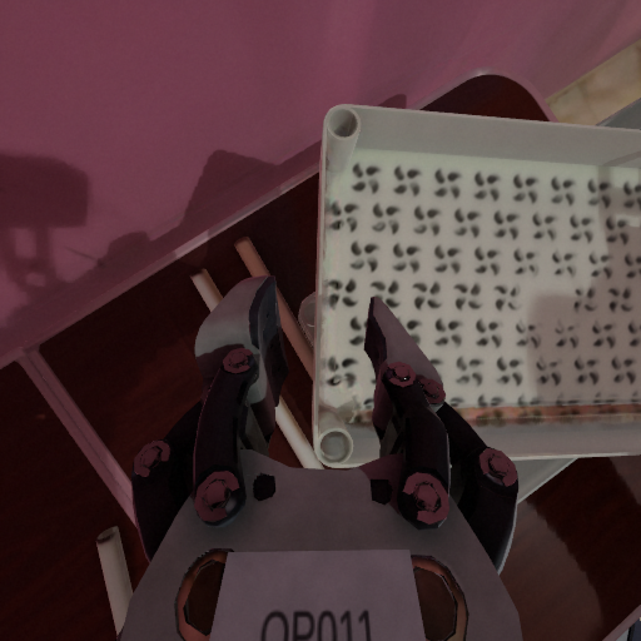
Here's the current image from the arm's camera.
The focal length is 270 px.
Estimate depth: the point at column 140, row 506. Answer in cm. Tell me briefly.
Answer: I'd estimate 6.4 cm.
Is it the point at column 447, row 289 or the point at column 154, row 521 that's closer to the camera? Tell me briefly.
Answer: The point at column 154, row 521 sits closer.
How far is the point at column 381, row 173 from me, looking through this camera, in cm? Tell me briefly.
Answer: Roughly 16.9 cm.
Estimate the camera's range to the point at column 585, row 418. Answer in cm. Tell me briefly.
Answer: 17.5 cm or so.
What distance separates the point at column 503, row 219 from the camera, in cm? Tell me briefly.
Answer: Maybe 17.6 cm.
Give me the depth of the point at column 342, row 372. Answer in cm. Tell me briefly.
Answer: Somewhere near 16.2 cm.
